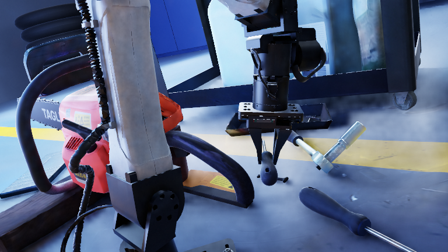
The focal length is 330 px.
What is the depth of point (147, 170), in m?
0.358
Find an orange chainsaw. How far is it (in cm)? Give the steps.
Position in the image: (37, 73)
Opposite edges: (52, 194), (56, 39)
Size in pixels = √((56 - 52)² + (194 - 39)²) = 155 px
Actual size ≈ 29.9 cm
Depth = focal length × actual size / size in pixels = 330 × 29.9 / 155 = 63.7 cm
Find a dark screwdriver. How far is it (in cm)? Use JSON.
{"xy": [268, 178], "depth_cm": 50.7}
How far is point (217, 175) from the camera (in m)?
0.631
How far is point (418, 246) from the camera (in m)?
0.383
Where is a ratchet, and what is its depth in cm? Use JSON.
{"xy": [347, 141], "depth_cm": 56.0}
